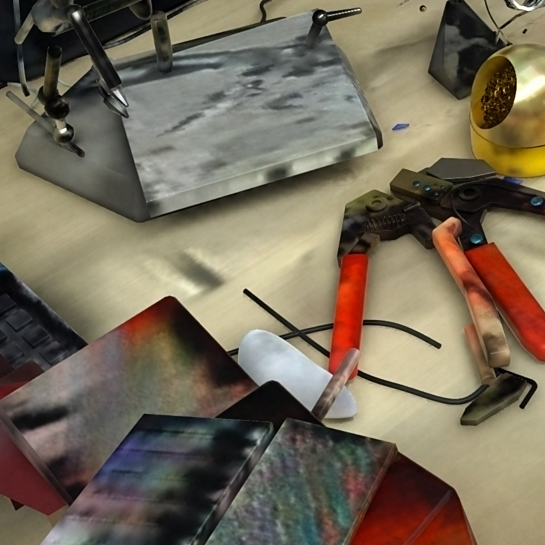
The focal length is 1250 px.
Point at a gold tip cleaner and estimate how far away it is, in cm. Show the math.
Location: (538, 118)
Opposite edges: (526, 42), (526, 177)
Apparent size = 177 − 42 = 135 px
Actual size ≈ 7.8 cm
Distance from the camera = focal length × actual size ÷ apparent size = 1250 × 7.8 ÷ 135 = 72.2 cm
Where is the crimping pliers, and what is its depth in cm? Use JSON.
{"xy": [386, 222], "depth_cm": 71.9}
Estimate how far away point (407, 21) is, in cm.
87.9
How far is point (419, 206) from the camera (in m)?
0.72
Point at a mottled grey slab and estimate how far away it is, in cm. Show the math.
Location: (187, 142)
Opposite edges: (129, 143), (350, 78)
Apparent size = √((350 − 129)² + (143 − 78)²) = 230 px
Actual size ≈ 14.1 cm
Distance from the camera = focal length × actual size ÷ apparent size = 1250 × 14.1 ÷ 230 = 76.6 cm
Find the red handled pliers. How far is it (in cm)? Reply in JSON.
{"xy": [509, 288], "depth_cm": 66.1}
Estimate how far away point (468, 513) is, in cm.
58.0
